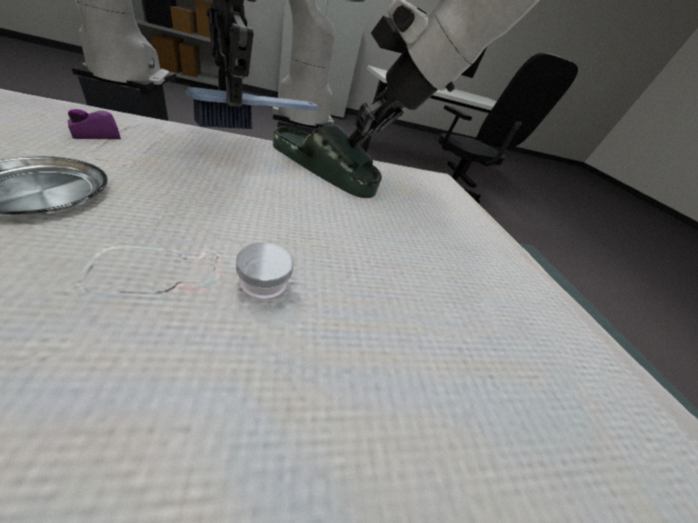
Next, the distance between the blue-grey utensil at x=223, y=116 and the purple block at x=92, y=122. [inches]
Answer:
About 9.1 inches
Camera distance of the spot at x=8, y=190 in inches?
Answer:
About 11.9 inches
Estimate the camera's range to the spot at x=111, y=52. [inches]
Answer:
About 24.4 inches
Tell me whether the spot at x=366, y=169 is closer to the camera than the blue-grey utensil at x=223, y=116.
Answer:
No
Is the plate at x=9, y=197 at a shallower depth than the purple block at x=92, y=122?
Answer:
Yes
